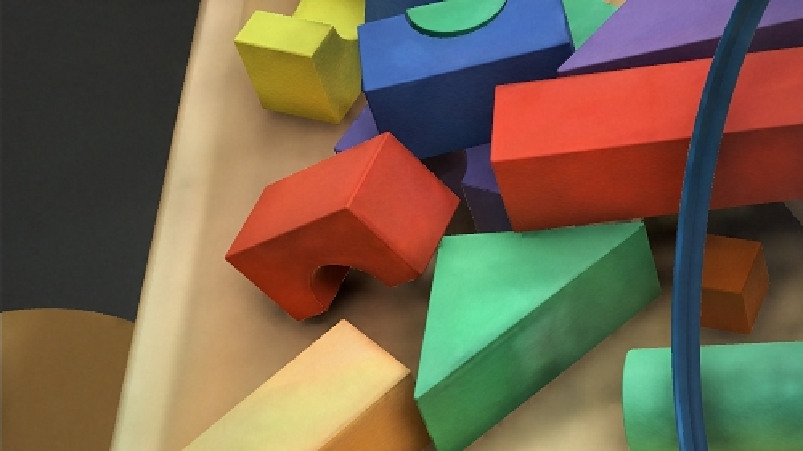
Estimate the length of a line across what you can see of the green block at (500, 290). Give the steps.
Actual size ≈ 6.0 cm
Endpoints: (458, 236), (563, 370)
Size in pixels = √((563 − 458)² + (370 − 236)²) = 170 px
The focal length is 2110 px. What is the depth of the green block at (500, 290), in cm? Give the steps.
Distance = focal length × actual size ÷ size in pixels = 2110 × 6.0 ÷ 170 = 74.5 cm
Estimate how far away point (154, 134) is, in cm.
238.7
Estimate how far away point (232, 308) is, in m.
0.794
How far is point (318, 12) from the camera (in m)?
0.863
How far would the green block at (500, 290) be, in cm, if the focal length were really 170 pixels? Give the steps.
Distance = focal length × actual size ÷ size in pixels = 170 × 6.0 ÷ 170 = 6.0 cm
